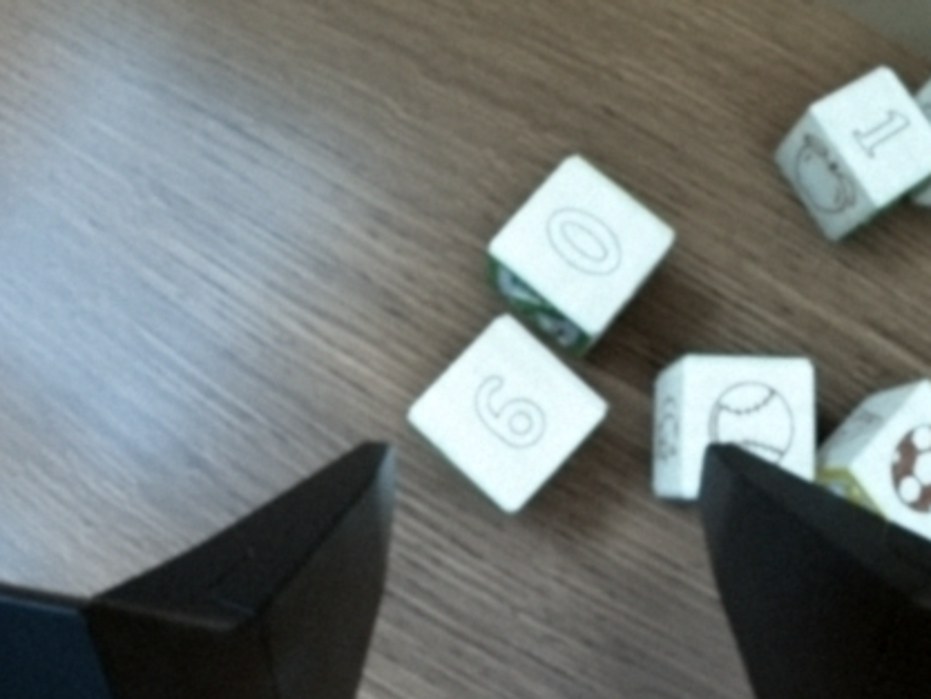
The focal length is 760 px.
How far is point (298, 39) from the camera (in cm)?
20.7
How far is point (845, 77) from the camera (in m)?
0.206
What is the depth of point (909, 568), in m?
0.062
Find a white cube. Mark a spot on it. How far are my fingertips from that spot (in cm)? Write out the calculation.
Where the fingertips would meet: pixel (548, 477), depth ≈ 10.9 cm
White cube: pixel (521, 427), depth ≈ 15.1 cm
Forward = object depth - fingertip depth = 15.1 - 10.9 = 4.2 cm
Right of the fingertips ≈ -0.3 cm
Down from the fingertips ≈ 0.0 cm
Distance = √(forward² + right² + down²) = √(4.2² + (-0.3)² + 0.0²) = 4.2 cm
